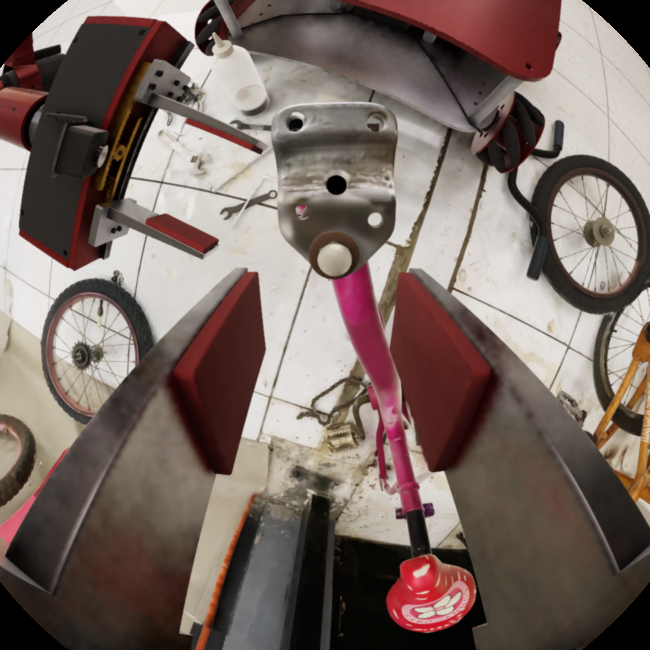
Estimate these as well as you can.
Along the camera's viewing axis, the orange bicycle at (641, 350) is 14.1 in out.
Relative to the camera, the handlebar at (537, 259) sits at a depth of 18.7 in.
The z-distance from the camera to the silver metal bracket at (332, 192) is 4.7 in.
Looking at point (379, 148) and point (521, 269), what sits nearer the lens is point (379, 148).
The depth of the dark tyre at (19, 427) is 17.9 in.
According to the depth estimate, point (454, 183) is 20.4 in from the camera.
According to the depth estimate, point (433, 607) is 7.4 in from the camera.
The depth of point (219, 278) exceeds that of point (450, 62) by 10.0 in.
